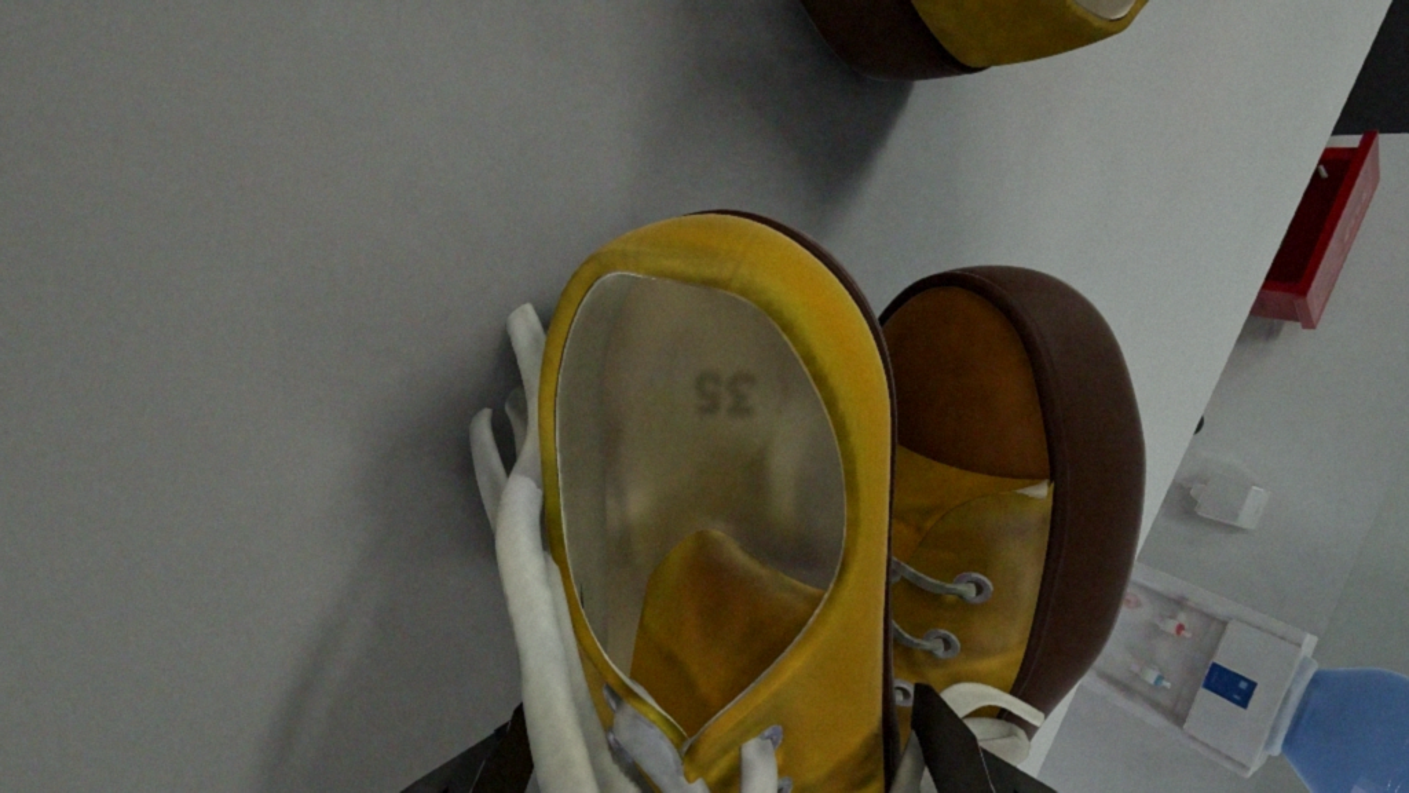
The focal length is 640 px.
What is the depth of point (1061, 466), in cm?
13.1
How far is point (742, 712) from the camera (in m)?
0.09
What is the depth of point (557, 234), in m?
0.14
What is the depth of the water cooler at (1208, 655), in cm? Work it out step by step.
Physical span ≈ 27.8 cm
Opposite edges: (1172, 735), (1233, 601)
Span in the image = √((1233 - 1172)² + (735 - 601)²) = 147 px
Distance = focal length × physical span / span in the image = 640 × 27.8 / 147 = 121.0 cm
